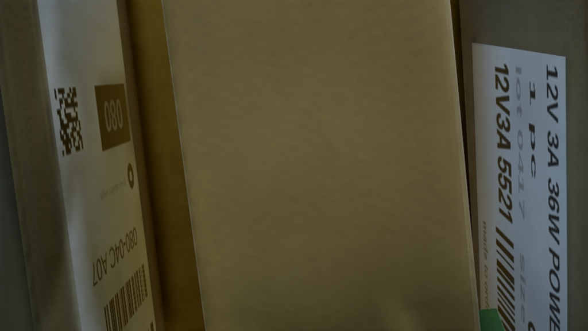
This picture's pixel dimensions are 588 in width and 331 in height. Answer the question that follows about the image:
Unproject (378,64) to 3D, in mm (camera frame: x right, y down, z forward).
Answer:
(15, -17, 120)

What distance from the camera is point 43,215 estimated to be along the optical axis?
0.507 feet

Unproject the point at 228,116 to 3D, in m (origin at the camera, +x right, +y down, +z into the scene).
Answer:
(-0.012, -0.009, 0.122)

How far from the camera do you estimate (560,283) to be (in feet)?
0.56

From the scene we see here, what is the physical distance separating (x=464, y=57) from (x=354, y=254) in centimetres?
14.0

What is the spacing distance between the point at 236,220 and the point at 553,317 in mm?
97

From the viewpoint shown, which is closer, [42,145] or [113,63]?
[42,145]

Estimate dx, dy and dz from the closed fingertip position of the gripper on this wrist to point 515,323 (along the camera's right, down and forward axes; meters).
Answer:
(0.053, 0.006, 0.051)

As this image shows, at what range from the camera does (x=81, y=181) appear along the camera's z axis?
182 millimetres

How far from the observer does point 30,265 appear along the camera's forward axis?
0.477 feet

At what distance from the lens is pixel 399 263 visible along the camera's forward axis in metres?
0.12

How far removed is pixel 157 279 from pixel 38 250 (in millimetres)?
111

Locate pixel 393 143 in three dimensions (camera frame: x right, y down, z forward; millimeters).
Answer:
(17, -4, 122)

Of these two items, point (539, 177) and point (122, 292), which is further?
point (122, 292)

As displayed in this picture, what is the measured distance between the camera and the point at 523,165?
0.19 m

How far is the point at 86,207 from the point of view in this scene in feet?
0.60

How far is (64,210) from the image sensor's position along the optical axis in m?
0.17

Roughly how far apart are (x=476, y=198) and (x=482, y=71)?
0.154 feet

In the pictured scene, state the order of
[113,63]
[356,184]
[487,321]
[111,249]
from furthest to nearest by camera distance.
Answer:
[113,63]
[111,249]
[487,321]
[356,184]

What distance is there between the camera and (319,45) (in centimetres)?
12.0

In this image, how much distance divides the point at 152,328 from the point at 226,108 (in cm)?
14.2

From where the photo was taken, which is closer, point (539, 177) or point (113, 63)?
point (539, 177)

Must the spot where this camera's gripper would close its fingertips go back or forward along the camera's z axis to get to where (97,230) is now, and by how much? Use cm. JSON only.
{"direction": "forward", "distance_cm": 3.3}

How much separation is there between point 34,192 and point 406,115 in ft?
0.27

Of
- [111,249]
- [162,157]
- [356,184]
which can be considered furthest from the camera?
[162,157]

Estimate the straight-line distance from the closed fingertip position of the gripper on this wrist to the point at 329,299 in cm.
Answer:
3.9

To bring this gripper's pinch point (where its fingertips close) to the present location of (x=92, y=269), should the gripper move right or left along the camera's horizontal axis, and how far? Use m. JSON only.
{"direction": "left", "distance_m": 0.067}
